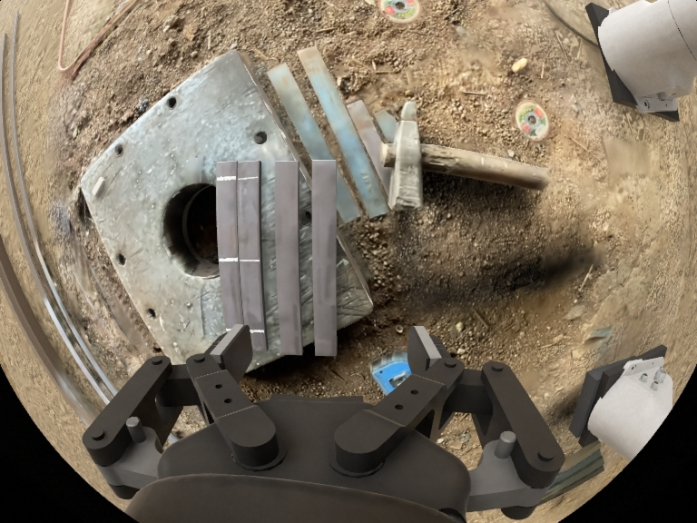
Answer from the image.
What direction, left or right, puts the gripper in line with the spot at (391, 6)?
For the spot at (391, 6), it's right.
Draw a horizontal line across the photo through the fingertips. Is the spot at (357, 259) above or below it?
The spot at (357, 259) appears above the fingertips in the photo.
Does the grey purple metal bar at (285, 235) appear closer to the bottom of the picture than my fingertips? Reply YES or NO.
NO.
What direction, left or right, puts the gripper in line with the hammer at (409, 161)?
For the hammer at (409, 161), it's right.
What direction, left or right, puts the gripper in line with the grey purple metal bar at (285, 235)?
For the grey purple metal bar at (285, 235), it's left.
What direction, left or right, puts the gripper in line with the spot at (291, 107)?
For the spot at (291, 107), it's left.
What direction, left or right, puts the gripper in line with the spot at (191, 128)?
For the spot at (191, 128), it's left.
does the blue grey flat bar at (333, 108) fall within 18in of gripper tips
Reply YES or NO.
YES
